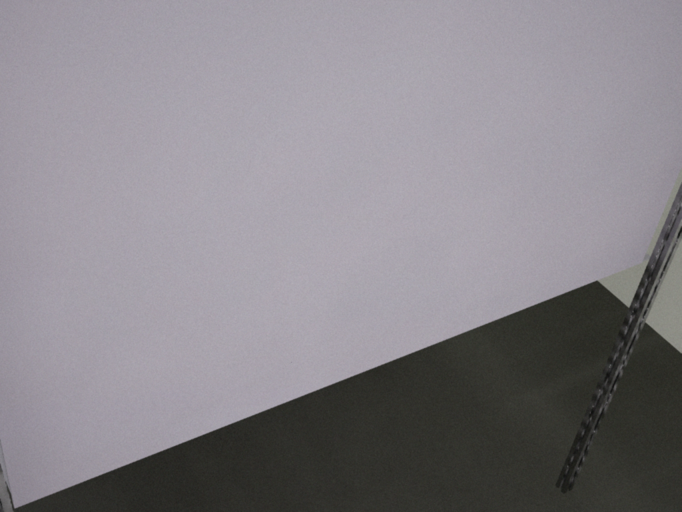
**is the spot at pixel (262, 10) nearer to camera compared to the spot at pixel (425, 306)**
Yes

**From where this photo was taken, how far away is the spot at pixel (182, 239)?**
110.9 centimetres

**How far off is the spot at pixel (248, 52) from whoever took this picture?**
99.6 centimetres

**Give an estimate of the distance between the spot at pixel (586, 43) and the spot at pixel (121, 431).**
84.5 centimetres

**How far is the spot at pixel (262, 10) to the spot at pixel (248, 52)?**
4.9 centimetres

